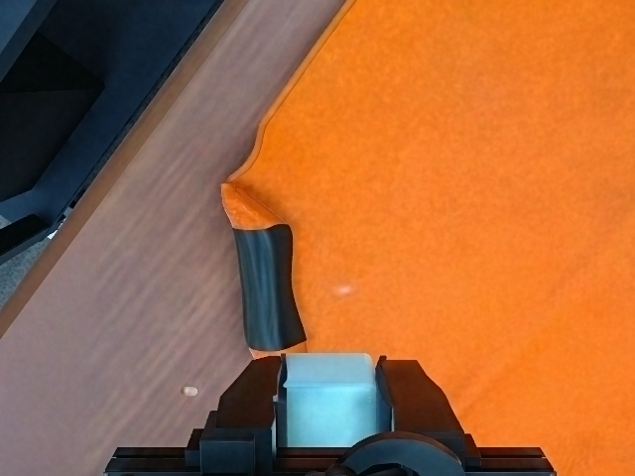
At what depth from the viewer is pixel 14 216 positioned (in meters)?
0.883

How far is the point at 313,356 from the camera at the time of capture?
0.194 meters

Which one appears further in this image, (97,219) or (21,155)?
(21,155)

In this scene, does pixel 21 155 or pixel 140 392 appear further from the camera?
pixel 21 155

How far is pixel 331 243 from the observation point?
0.265 meters

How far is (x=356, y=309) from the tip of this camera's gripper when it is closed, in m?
0.078

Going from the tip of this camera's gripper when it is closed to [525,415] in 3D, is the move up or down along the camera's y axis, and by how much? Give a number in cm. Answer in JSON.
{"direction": "down", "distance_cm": 2.8}

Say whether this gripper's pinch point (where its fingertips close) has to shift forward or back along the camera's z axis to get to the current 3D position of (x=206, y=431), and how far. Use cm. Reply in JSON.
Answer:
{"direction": "back", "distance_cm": 4.9}

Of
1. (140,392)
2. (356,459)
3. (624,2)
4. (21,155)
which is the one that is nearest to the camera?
(356,459)

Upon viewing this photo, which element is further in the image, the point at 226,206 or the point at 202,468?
the point at 226,206

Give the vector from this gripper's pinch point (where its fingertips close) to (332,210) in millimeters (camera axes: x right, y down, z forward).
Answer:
(3, -55, 66)

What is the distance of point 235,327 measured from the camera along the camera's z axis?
277 millimetres

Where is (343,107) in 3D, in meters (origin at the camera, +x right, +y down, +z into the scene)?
(0.010, -0.048, 0.254)

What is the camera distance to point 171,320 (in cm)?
27.6

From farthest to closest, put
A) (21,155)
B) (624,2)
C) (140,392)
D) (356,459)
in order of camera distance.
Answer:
1. (21,155)
2. (140,392)
3. (624,2)
4. (356,459)

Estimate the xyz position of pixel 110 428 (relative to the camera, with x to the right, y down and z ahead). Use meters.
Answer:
(-0.085, 0.079, 0.286)

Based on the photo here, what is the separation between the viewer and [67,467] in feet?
0.949

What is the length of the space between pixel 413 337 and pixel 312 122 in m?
0.093

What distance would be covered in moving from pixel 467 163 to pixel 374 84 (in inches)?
1.80

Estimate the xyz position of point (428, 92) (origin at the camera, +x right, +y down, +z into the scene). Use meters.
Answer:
(0.041, -0.053, 0.254)

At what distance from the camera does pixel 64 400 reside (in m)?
0.282

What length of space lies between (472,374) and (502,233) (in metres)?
0.058

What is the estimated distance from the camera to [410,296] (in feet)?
0.888

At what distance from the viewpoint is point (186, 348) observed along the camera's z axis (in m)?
0.278

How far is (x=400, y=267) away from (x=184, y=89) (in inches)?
4.16

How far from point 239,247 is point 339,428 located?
0.332 feet

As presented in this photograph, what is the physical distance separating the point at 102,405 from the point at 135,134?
11.1 cm
